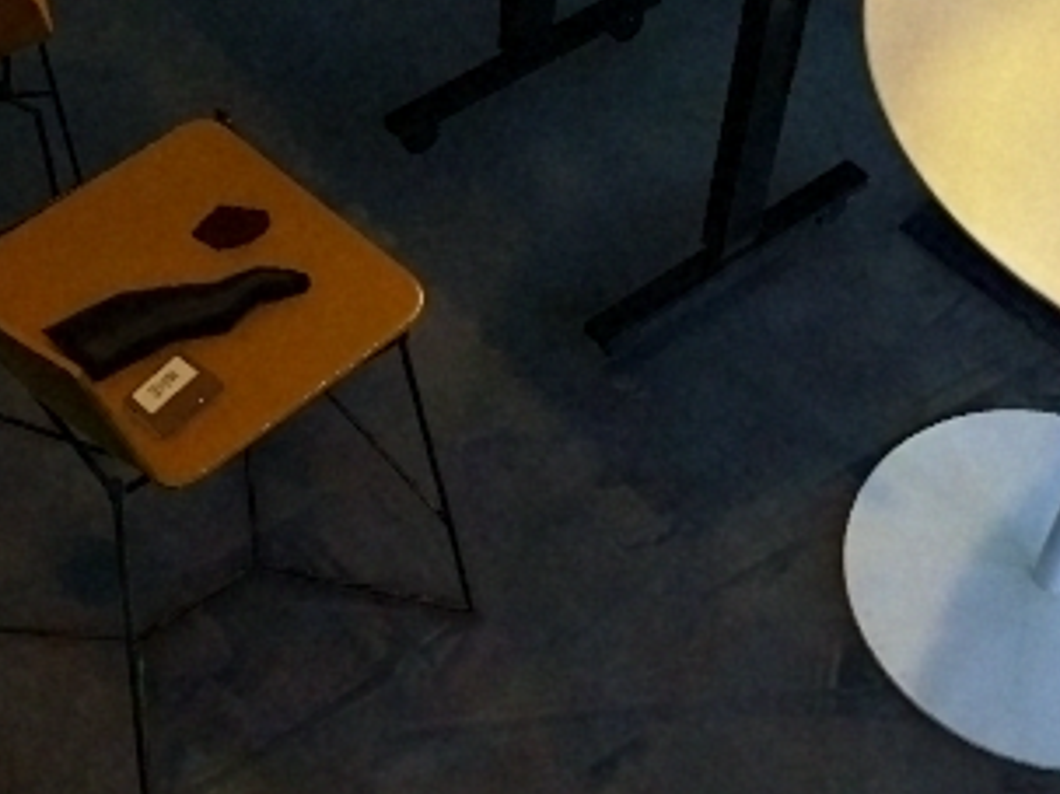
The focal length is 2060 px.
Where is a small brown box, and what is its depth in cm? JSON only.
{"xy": [176, 383], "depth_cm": 221.8}
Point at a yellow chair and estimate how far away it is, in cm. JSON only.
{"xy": [316, 327], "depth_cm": 229.1}
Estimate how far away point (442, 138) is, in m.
3.459
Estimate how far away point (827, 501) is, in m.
3.050
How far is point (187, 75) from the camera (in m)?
3.514
